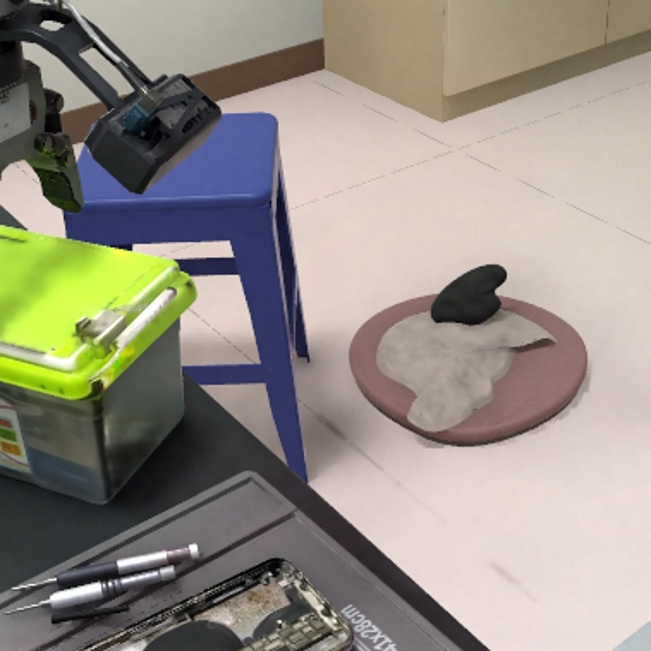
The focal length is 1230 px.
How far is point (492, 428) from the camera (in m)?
1.787
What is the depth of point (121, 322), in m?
0.638
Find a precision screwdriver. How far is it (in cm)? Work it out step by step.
Pixel: (64, 596)
Edges: (3, 614), (175, 571)
Size in pixels = sqrt((175 - 3)^2 + (614 - 571)^2) = 177 px
Actual size ≈ 8.7 cm
Depth = focal length * actual size / size in pixels = 1230 * 8.7 / 177 = 60.5 cm
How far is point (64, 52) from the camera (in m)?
0.589
